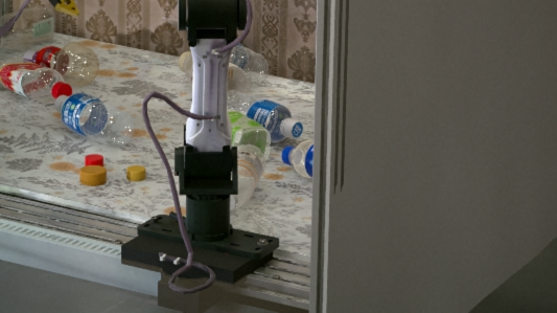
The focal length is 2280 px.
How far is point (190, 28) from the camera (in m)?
3.02
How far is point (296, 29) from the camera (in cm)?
399.0
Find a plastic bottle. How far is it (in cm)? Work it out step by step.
Position in the image: (119, 130)
Edges: (88, 137), (106, 102)
Size in pixels = √((106 - 88)² + (137 - 102)²) = 39 px
True size ≈ 6.2 cm
Distance = focal length · true size / size in pixels = 2280 · 6.2 / 39 = 362.5 cm
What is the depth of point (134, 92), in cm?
390.0
